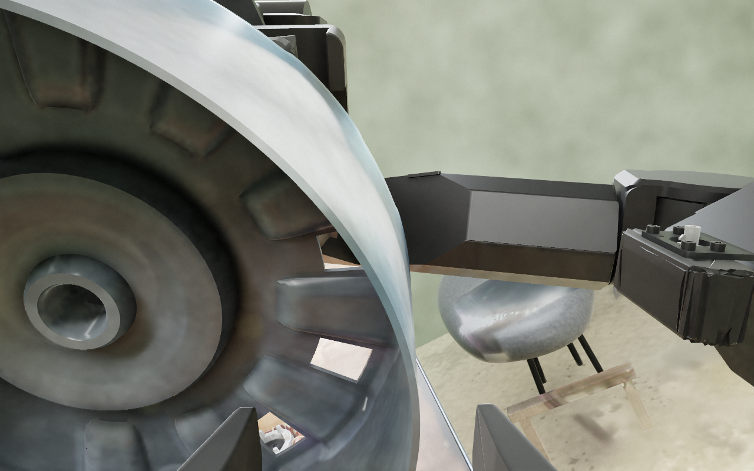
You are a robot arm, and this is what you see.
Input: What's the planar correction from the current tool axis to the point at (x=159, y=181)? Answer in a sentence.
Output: The move is 0.041 m left and 0.032 m up.
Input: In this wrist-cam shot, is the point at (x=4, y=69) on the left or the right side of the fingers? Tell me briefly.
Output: Left, I think.
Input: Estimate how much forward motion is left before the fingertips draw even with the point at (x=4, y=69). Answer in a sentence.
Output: The point at (x=4, y=69) is 0.037 m ahead.
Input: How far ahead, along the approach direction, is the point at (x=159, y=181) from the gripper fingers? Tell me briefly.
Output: 0.036 m forward.
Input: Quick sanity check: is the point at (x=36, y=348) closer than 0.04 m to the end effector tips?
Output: no
